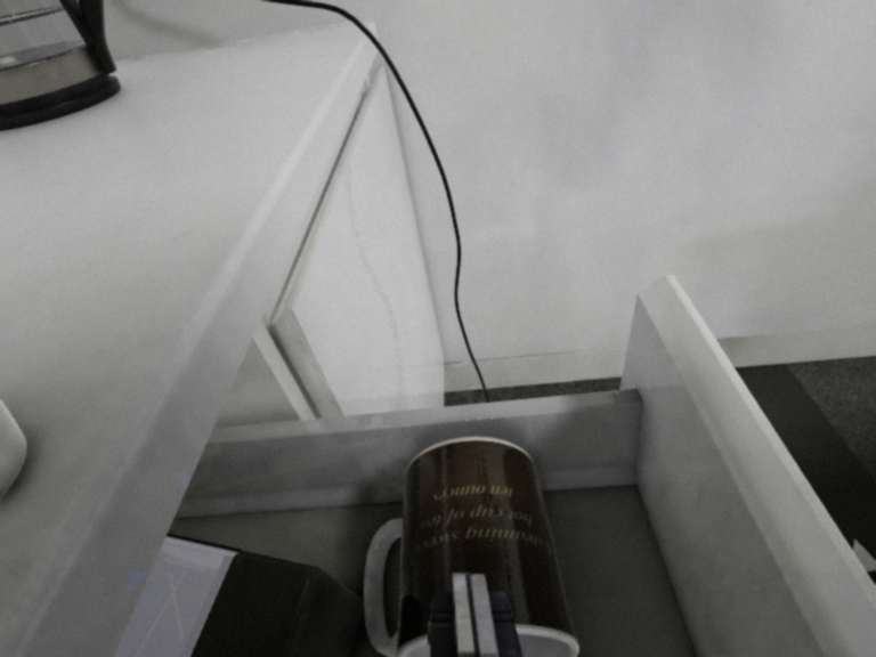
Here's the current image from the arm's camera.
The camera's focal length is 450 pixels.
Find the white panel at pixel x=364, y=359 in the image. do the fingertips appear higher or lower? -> lower
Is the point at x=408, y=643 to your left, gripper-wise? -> yes
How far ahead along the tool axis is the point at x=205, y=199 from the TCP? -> roughly 0.140m
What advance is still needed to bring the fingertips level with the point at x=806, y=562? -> roughly 0.008m
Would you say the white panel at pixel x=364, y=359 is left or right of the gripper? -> left
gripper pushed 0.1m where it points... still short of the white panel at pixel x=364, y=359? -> yes
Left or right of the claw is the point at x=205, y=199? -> left
